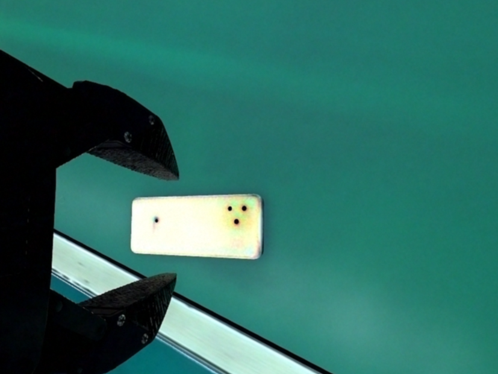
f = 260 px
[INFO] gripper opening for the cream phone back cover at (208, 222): 0.05 meters
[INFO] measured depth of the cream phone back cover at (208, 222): 0.21 meters
